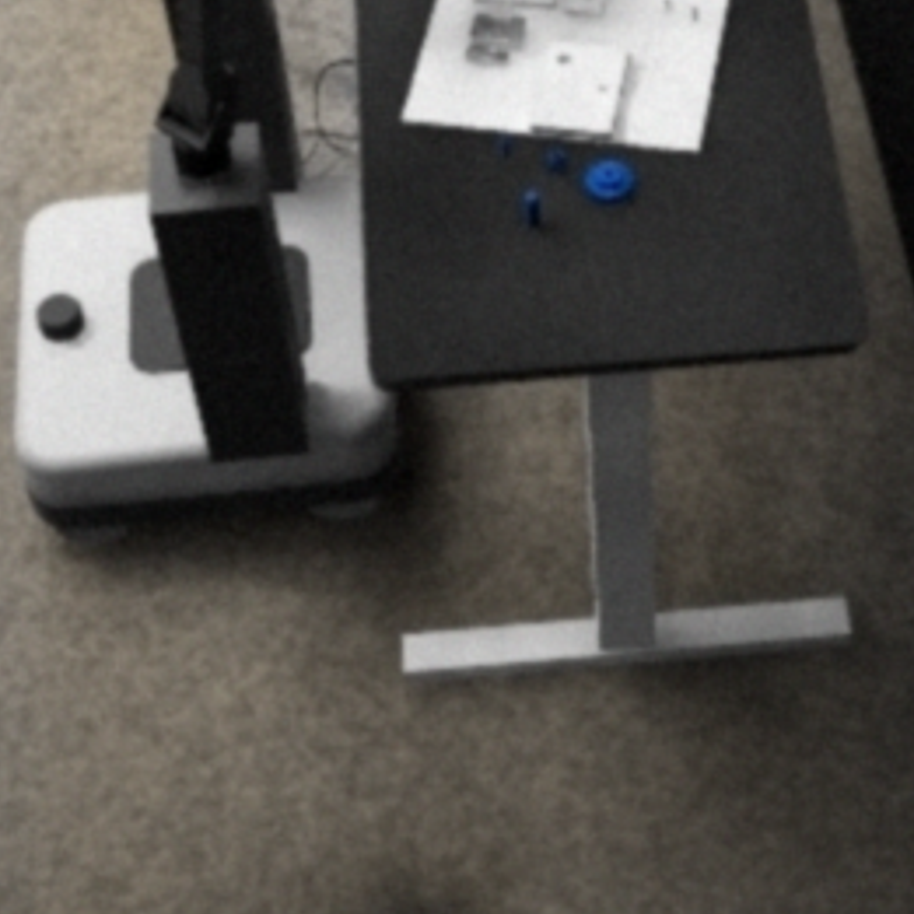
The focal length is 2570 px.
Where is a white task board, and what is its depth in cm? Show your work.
Position in the image: (548, 50)
Opposite edges: (431, 17), (717, 48)
Size in pixels = √((717 − 431)² + (48 − 17)²) = 288 px
Physical size ≈ 38.2 cm
Distance = focal length × physical size ÷ size in pixels = 2570 × 38.2 ÷ 288 = 340.9 cm
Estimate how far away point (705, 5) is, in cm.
339.7
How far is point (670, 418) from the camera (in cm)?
394.5
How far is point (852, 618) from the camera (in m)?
3.71
